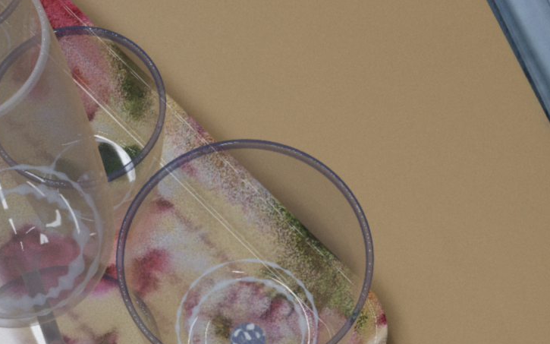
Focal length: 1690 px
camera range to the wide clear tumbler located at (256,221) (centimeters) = 61.0
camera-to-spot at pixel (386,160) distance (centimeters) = 67.1
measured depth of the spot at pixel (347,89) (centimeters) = 68.4
